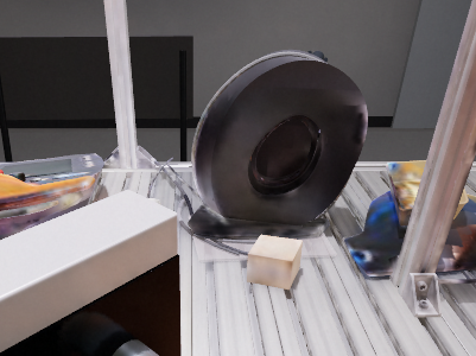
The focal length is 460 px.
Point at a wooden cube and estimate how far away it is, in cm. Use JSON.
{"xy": [283, 261], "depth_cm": 51.4}
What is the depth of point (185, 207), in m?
0.708
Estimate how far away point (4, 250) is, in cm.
11.0
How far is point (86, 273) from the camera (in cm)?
10.9
